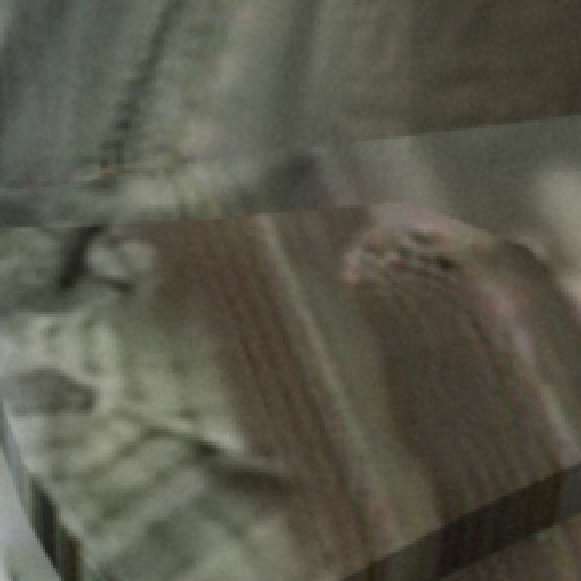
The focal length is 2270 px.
Please tell me the depth of the brown-grey slab at pixel <425, 353> as seen from the camera.
a: 98 mm
b: 49 mm
c: 198 mm
d: 399 mm
=> d
What's the depth to the surface at <150, 566>?
a: 190 mm
b: 360 mm
=> b
How far is the surface at <577, 478> from where the picture was taken?
a: 692 mm
b: 213 mm
c: 384 mm
d: 118 mm
=> c
From the camera, how far is the surface at <59, 451>?
a: 560 mm
b: 378 mm
c: 830 mm
=> b
What's the z-distance of the surface at <139, 483> from the camera?
a: 253 mm
b: 550 mm
c: 172 mm
d: 373 mm
=> d
What is the true 3D distance from the surface at <59, 451> to the brown-grey slab at pixel <425, 353>?
a: 67 mm
b: 30 mm
c: 45 mm
=> a
